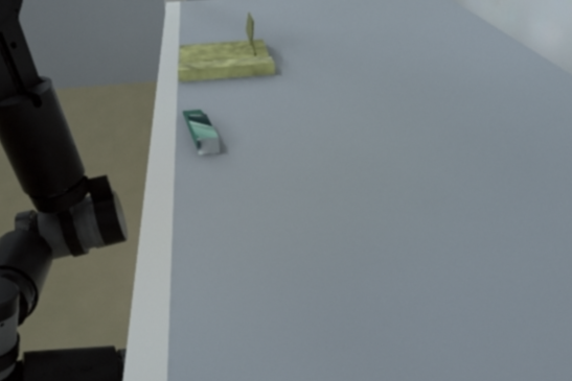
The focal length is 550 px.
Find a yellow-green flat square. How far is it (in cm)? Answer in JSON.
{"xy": [210, 57], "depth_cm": 73.5}
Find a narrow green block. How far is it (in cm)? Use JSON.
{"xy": [210, 140], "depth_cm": 51.9}
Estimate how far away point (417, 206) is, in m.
0.438
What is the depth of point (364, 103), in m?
0.603
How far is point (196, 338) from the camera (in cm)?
33.4
